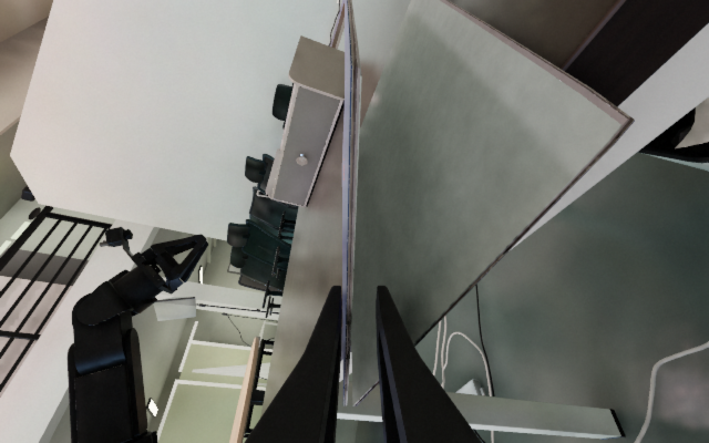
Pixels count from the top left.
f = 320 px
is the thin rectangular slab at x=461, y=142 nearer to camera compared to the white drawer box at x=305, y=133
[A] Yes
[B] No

[A]

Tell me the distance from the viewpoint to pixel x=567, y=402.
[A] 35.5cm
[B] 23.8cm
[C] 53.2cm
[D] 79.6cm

[D]

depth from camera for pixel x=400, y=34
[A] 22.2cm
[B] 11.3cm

[A]

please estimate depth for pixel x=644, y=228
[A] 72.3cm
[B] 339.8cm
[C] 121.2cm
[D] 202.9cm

[A]

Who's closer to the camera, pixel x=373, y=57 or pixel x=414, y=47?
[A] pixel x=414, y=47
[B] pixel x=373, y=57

[A]

